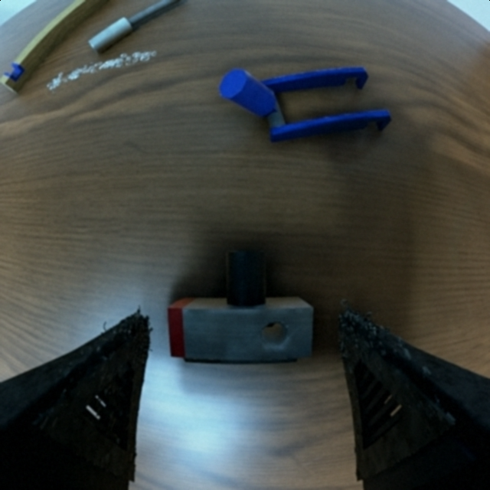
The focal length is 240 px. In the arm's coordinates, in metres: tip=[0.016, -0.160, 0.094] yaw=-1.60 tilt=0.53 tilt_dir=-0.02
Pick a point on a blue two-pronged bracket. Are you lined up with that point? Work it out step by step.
Blue two-pronged bracket: pixel (248, 94)
Spot straight below the gripper: (243, 320)
Offset right in the picture ~ 0.003 m
Offset up in the picture ~ 0.087 m
Picture right, in the arm's axes = (cos(yaw), sin(yaw)) = (cos(-1.60), sin(-1.60)) = (-0.029, -1.000)
Picture up, in the arm's axes = (-sin(yaw), cos(yaw)) = (1.000, -0.029)
Move = offset right * picture right + offset up * picture up = 0.003 * (-0.029, -1.000) + 0.087 * (1.000, -0.029) = (0.087, -0.006) m
New position = tip + move = (0.016, -0.160) + (0.087, -0.006) = (0.103, -0.166) m
Length of the move = sqrt(0.087**2 + (-0.006)**2) = 0.087 m
Lined up (within 0.02 m)? 0.087 >= 0.02, so no
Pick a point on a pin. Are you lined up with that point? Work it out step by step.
Pin: pixel (106, 41)
Spot straight below the gripper: (243, 320)
Offset right in the picture ~ -0.095 m
Offset up in the picture ~ 0.177 m
Picture right, in the arm's axes = (cos(yaw), sin(yaw)) = (cos(-1.60), sin(-1.60)) = (-0.029, -1.000)
Picture up, in the arm's axes = (-sin(yaw), cos(yaw)) = (1.000, -0.029)
Move = offset right * picture right + offset up * picture up = -0.095 * (-0.029, -1.000) + 0.177 * (1.000, -0.029) = (0.180, 0.090) m
New position = tip + move = (0.016, -0.160) + (0.180, 0.090) = (0.196, -0.070) m
Length of the move = sqrt(0.180**2 + 0.090**2) = 0.201 m
Lined up (within 0.02 m)? 0.201 >= 0.02, so no
